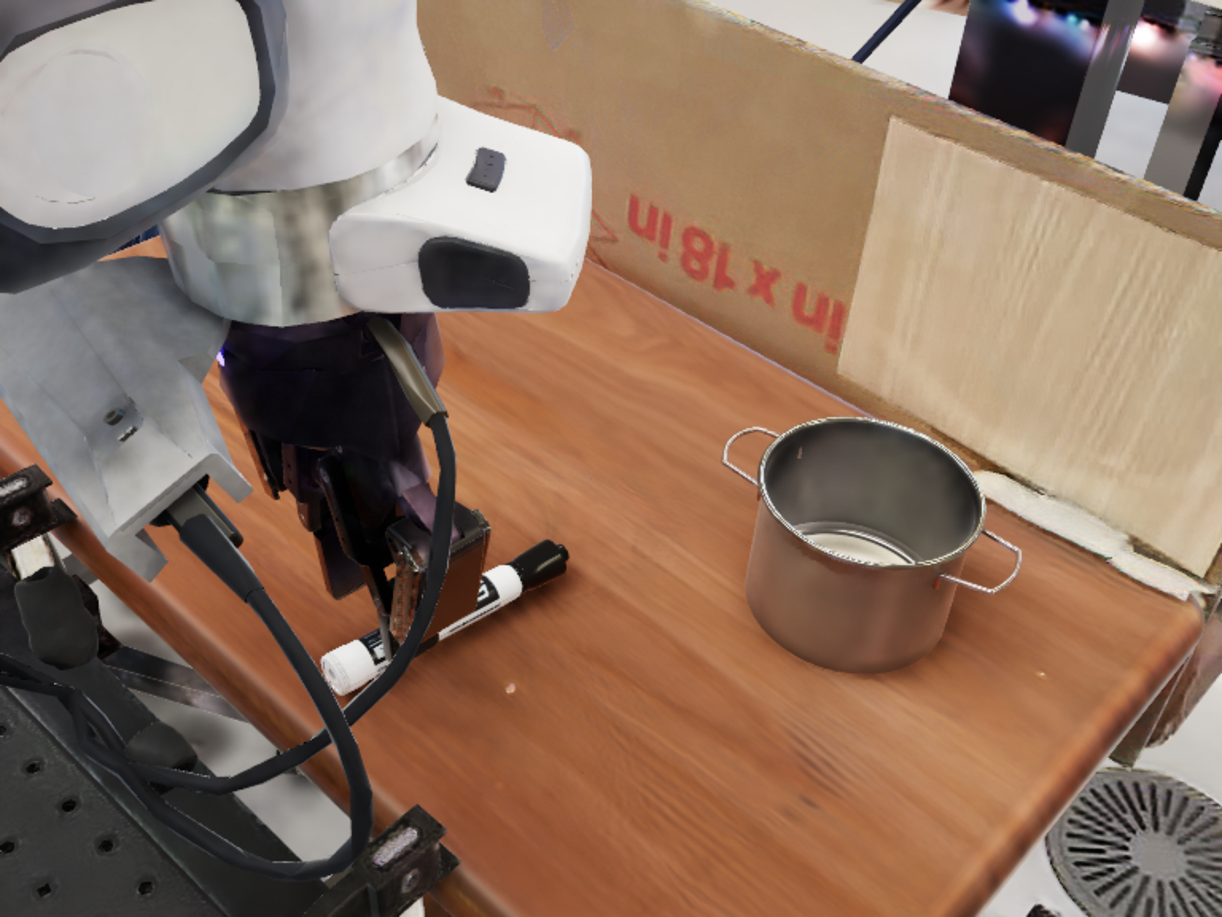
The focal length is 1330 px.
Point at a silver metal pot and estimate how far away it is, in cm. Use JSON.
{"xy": [818, 575], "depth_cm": 54.3}
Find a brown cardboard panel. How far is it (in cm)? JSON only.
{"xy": [972, 277], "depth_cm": 64.5}
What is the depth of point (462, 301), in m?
0.386
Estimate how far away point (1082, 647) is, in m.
0.591
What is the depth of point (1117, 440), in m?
0.629
